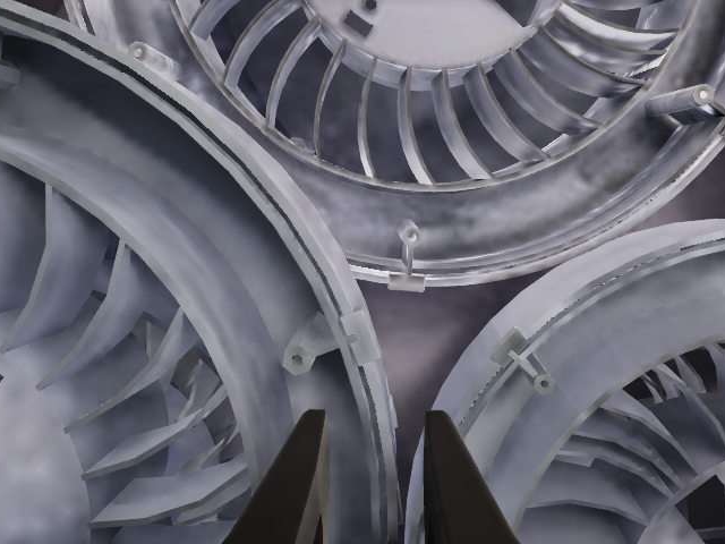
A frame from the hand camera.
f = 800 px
Which has the lower depth value, the spot at pixel <450, 452> or the spot at pixel <522, 295>?
the spot at pixel <450, 452>
Tell me how far it is between the spot at pixel <50, 481> and the spot at pixel <153, 419>. Use cm. A rough figure will do.
3 cm
At what distance from the camera does the spot at pixel <580, 383> appear? Use cm. A rough figure will do.
17 cm
Let me check the distance from the spot at pixel <450, 452> to the spot at pixel <495, 359>. Use cm. A rough figure will do.
6 cm
Which is nearer to the camera, would you say: the spot at pixel <50, 481> or the spot at pixel <153, 419>?
the spot at pixel <50, 481>
The spot at pixel <495, 359> or the spot at pixel <225, 406>, farther from camera?
the spot at pixel <225, 406>
